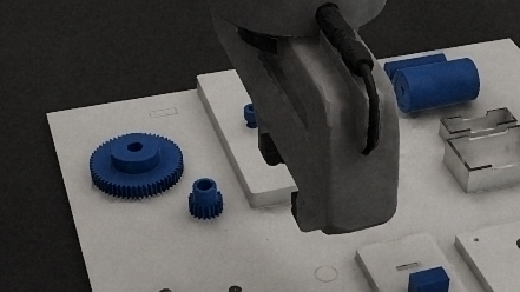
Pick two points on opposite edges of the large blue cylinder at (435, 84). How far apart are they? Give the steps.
Real span ≈ 3.3 cm
Opposite edges: (432, 63), (440, 107)
Apparent span = √((440 − 432)² + (107 − 63)²) = 45 px
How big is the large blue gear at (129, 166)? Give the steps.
Real span ≈ 6.3 cm
Opposite edges: (89, 166), (183, 166)
Apparent span = 183 − 89 = 94 px
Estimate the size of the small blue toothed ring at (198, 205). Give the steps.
Real span ≈ 2.7 cm
Opposite edges: (205, 177), (205, 219)
Apparent span = 219 − 177 = 42 px
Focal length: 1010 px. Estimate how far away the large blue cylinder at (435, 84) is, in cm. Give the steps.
Depth = focal length × real span ÷ apparent span = 1010 × 3.3 ÷ 45 = 74.1 cm
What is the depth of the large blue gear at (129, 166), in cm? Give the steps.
Depth = focal length × real span ÷ apparent span = 1010 × 6.3 ÷ 94 = 67.7 cm
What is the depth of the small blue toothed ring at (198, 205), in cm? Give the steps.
Depth = focal length × real span ÷ apparent span = 1010 × 2.7 ÷ 42 = 64.9 cm
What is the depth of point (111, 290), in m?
0.608
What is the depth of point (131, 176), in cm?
67.6
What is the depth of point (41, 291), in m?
0.612
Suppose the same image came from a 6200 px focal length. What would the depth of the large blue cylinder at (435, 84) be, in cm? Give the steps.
Depth = focal length × real span ÷ apparent span = 6200 × 3.3 ÷ 45 = 454.7 cm
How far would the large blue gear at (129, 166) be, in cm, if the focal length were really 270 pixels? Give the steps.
Depth = focal length × real span ÷ apparent span = 270 × 6.3 ÷ 94 = 18.1 cm
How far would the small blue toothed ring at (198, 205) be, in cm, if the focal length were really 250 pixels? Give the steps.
Depth = focal length × real span ÷ apparent span = 250 × 2.7 ÷ 42 = 16.1 cm
